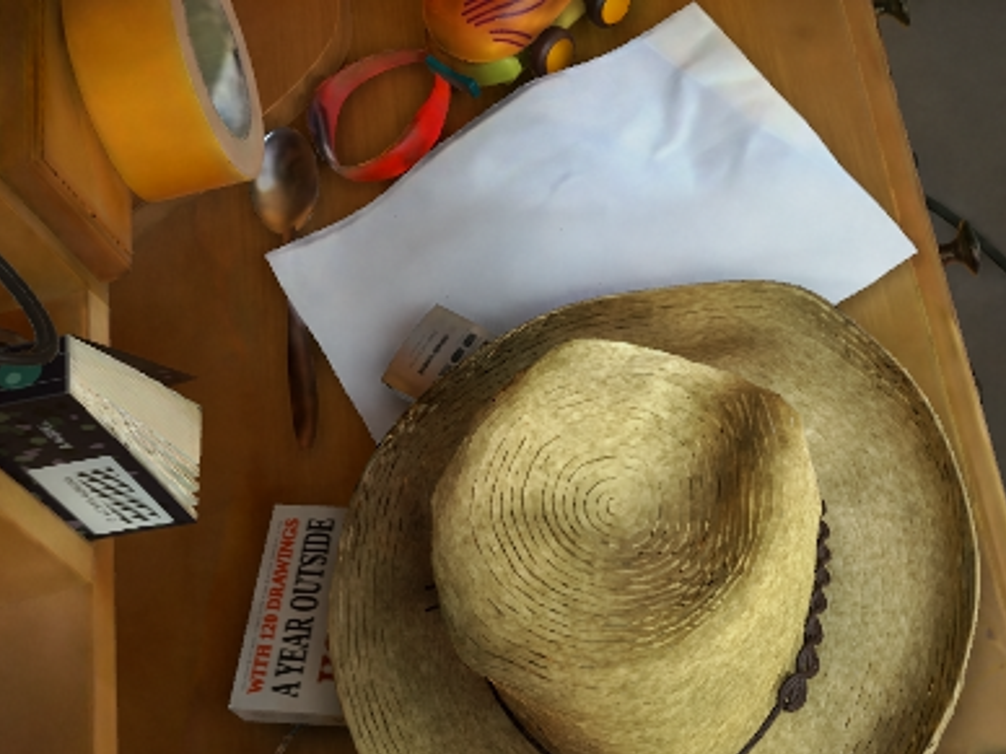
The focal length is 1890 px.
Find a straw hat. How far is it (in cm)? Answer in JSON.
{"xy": [688, 475], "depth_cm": 78.1}
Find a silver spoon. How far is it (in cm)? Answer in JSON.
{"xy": [281, 185], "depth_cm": 104.3}
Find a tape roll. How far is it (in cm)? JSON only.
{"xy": [143, 71], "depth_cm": 81.9}
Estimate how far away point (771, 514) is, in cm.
74.6
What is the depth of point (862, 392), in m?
0.899
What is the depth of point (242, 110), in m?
0.910
